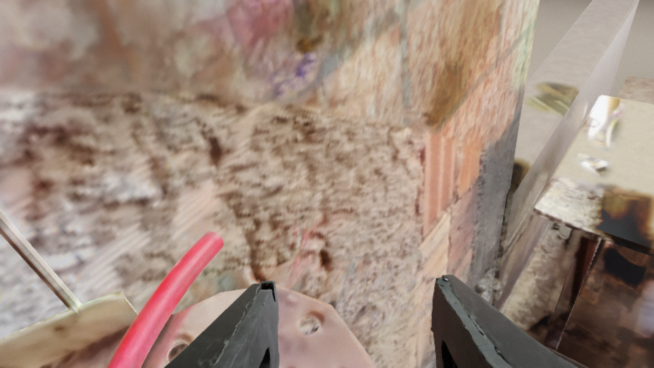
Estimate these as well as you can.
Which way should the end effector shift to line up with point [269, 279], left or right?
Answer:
left
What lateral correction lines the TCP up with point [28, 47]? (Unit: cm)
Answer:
14.2 centimetres left
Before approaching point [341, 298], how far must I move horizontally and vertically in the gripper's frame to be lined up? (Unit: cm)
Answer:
0.3 centimetres right; 30.8 centimetres down
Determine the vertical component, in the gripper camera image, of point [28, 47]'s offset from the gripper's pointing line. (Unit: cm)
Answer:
3.0 centimetres up
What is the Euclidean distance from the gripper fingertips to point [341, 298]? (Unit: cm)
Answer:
around 44.0 centimetres
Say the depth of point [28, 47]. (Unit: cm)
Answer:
around 19.0 centimetres
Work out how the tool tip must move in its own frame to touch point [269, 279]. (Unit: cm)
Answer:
6.4 centimetres left; 19.7 centimetres down; 22.3 centimetres forward
